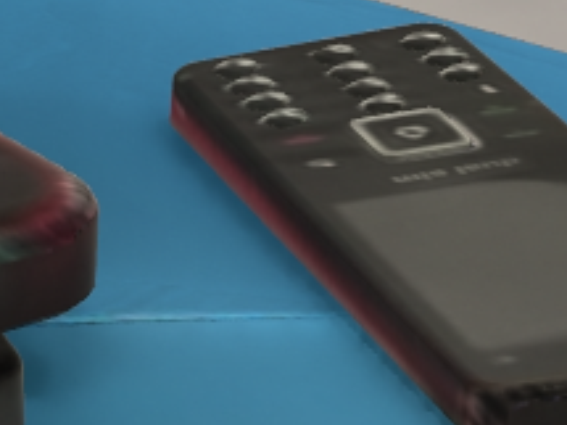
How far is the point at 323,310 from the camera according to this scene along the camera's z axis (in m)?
1.017

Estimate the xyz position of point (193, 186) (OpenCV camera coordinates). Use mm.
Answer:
(-14, -4, 1056)

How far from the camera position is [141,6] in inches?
44.10

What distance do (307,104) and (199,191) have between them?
0.022m

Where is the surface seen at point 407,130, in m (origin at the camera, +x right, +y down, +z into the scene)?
(0.019, -0.013, 1.048)

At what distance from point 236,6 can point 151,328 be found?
0.123m

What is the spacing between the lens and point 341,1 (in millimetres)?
1124

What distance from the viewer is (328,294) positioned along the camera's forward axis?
1022 mm

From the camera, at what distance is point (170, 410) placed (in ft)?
3.231

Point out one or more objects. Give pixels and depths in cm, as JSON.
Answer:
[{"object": "black keypad phone", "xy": [420, 201], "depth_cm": 102.7}]

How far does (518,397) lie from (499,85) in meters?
0.108

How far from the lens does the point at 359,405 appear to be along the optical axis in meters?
0.988

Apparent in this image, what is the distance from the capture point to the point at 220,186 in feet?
3.465

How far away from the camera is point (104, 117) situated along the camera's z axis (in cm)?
107.9
